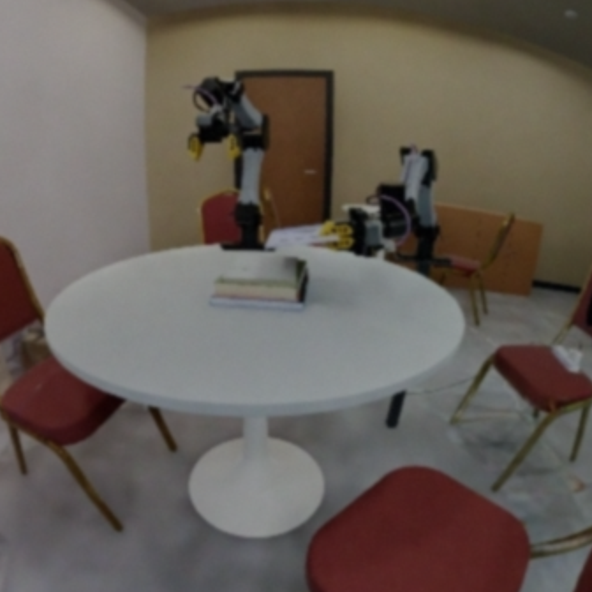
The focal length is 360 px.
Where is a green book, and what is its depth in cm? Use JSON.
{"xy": [291, 291], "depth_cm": 68.7}
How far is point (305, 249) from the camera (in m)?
1.24
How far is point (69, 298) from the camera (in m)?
0.76
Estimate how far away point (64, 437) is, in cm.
82.3
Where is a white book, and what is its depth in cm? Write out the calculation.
Location: (259, 266)
Edge pixels: (229, 269), (296, 269)
Size in pixels = 296 - 229 = 67 px
Actual size ≈ 14.7 cm
Distance from the camera = focal length × actual size / size in pixels = 360 × 14.7 / 67 = 79.0 cm
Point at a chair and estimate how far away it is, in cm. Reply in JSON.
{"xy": [57, 418], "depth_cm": 82.8}
